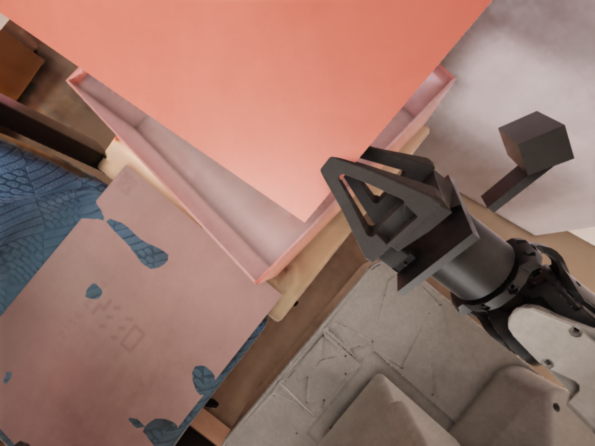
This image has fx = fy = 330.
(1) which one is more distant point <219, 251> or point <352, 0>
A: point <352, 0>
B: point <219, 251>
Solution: B
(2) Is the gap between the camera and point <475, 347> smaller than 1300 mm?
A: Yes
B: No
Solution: A
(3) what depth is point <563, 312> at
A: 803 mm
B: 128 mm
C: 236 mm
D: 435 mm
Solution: C
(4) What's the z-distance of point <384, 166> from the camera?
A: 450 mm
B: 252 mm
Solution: A
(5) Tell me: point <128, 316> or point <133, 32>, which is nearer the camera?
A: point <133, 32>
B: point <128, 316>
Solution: A
